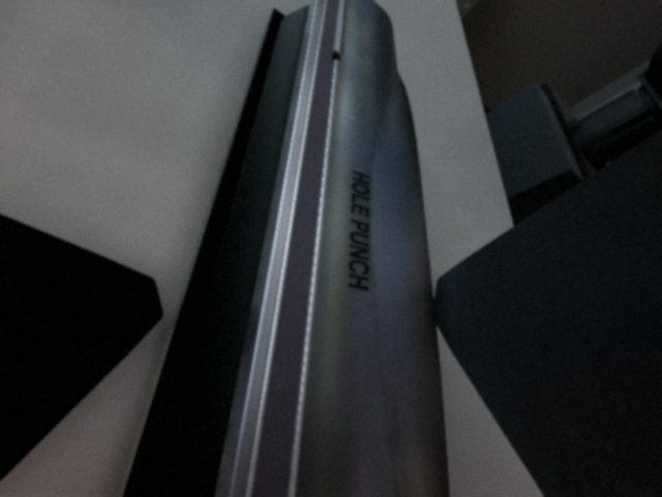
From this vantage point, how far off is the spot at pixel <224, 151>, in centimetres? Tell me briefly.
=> That's 11.1cm.
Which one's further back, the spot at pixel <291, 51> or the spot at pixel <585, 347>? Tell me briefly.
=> The spot at pixel <291, 51>.
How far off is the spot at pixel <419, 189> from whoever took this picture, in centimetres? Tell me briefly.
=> The camera is 9.0cm from the spot at pixel <419, 189>.
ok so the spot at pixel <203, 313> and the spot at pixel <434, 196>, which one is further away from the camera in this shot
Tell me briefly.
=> That's the spot at pixel <434, 196>.
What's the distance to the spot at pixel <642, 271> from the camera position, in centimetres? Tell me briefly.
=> 2.7cm, roughly.
